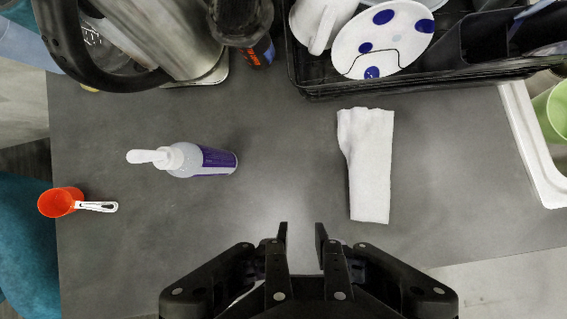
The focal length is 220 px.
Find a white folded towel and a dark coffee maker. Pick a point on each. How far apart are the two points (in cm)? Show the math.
White folded towel: pixel (367, 188), depth ≈ 38.0 cm
Dark coffee maker: pixel (246, 13), depth ≈ 30.0 cm
Offset across the image ≈ 31.9 cm
Depth offset = 38.0 - 30.0 = 8.0 cm
Distance = sqrt(offset across the image^2 + depth offset^2) = sqrt(31.9^2 + 8.0^2) = 32.9 cm
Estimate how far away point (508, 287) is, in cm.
110.1
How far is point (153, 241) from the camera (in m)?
0.419
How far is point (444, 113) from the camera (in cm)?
39.0
